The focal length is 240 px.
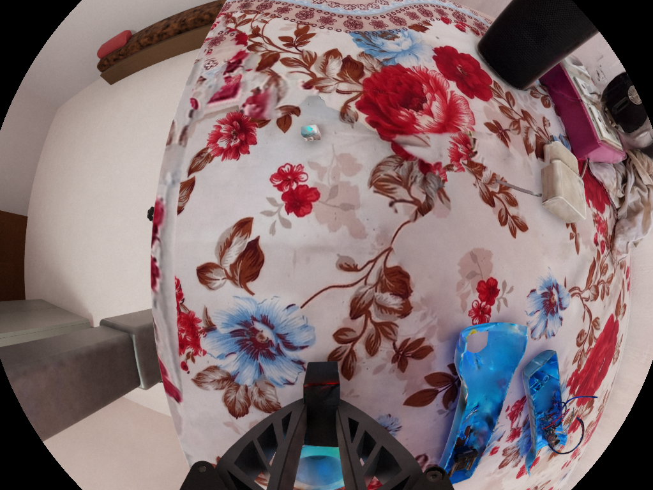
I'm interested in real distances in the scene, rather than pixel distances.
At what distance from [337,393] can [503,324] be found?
0.423 feet

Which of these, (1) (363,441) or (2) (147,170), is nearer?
(1) (363,441)

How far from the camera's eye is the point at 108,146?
3.260 ft

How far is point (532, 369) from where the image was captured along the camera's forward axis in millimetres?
125

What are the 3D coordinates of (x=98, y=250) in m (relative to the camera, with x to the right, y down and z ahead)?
(-1.324, 0.034, 0.936)

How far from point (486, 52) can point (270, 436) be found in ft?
1.12

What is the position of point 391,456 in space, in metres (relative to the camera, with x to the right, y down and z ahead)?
(0.022, 0.073, 0.057)

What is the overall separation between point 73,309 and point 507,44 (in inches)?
83.51

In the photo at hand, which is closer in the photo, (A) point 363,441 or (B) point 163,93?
(A) point 363,441

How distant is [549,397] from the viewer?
0.12m

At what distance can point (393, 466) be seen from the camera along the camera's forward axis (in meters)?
0.06

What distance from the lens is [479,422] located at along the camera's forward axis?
12.6cm

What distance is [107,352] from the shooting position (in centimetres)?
21.6

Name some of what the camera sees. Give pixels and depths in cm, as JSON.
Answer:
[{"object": "black rectangular block", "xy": [324, 388], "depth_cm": 9.4}, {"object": "blue flashlight housing", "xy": [537, 374], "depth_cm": 12.8}, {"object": "off-white block", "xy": [567, 181], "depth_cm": 12.1}]

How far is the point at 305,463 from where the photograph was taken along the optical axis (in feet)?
0.40

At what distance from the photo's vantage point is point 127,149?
3.230ft

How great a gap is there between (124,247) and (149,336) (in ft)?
3.23

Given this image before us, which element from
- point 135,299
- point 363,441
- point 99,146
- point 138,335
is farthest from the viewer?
point 99,146
